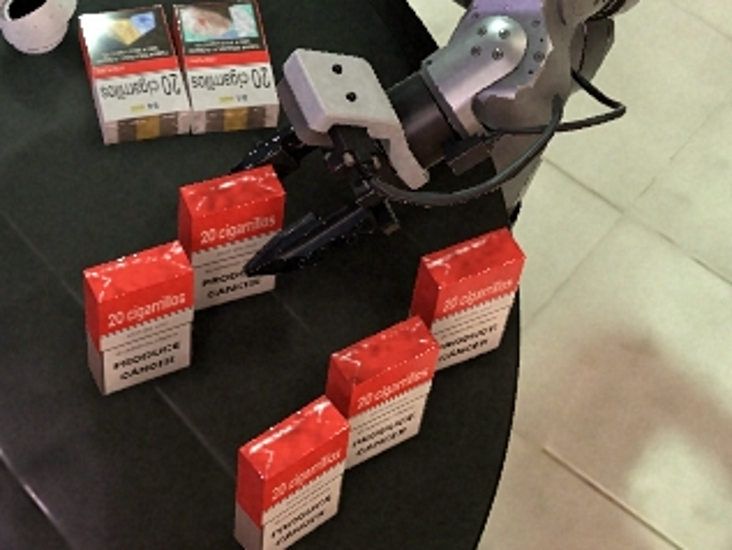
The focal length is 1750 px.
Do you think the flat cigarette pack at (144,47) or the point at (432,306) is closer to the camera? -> The point at (432,306)
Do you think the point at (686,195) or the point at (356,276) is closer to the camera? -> The point at (356,276)
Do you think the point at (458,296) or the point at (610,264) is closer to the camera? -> The point at (458,296)
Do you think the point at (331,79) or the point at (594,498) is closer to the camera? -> The point at (331,79)
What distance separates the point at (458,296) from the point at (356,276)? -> 11.1cm
